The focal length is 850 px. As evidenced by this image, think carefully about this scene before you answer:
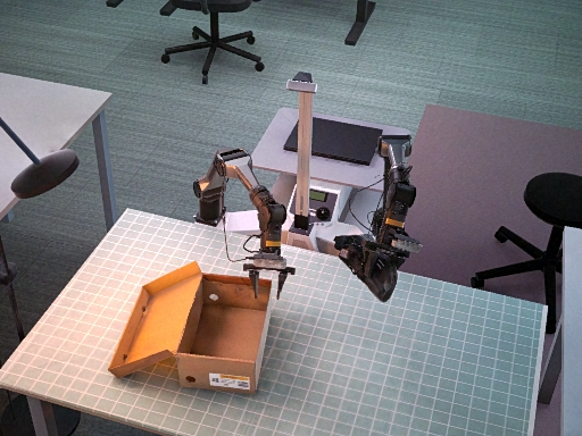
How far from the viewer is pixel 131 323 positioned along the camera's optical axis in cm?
240.6

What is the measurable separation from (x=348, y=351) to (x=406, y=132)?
1097 mm

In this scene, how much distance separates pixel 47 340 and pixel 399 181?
1.081 metres

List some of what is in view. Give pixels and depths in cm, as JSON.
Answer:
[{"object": "brown cardboard shoe box", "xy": [221, 343], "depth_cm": 239.1}, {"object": "black shoe", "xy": [383, 270], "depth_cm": 224.7}]

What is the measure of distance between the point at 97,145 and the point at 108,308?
3.989 feet

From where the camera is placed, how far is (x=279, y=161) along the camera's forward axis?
3009 mm

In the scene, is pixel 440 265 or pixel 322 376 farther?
pixel 440 265

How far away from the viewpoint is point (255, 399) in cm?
224.3

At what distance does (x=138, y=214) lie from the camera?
9.353ft

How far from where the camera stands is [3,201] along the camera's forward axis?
9.371 ft

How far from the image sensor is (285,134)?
10.338 feet

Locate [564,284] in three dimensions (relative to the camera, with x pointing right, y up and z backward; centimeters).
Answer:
(85.1, -20.7, -263.7)

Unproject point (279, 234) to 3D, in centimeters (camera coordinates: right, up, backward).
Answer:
(-3.3, -4.5, -231.6)

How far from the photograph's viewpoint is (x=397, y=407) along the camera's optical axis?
88.05 inches

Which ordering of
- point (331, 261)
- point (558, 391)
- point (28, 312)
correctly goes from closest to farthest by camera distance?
point (331, 261) → point (558, 391) → point (28, 312)

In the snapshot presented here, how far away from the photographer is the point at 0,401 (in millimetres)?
3153

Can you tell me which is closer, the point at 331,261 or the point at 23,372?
the point at 23,372

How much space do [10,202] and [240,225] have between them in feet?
2.554
